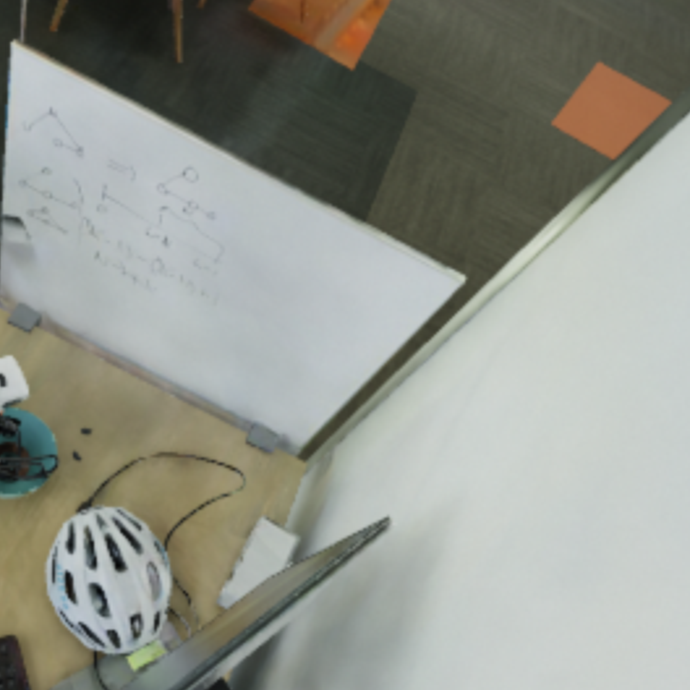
Work out how far the white bike helmet at [124, 578] is from the camera's viewpoint. Report lengths in mm.
Roughly 1014 mm.
depth from camera for the spot at [74, 82]
Report lengths in mm.
Roughly 989 mm.
ok so the spot at [670, 518] and the spot at [516, 275], which one is further away from the camera in this shot
The spot at [516, 275].
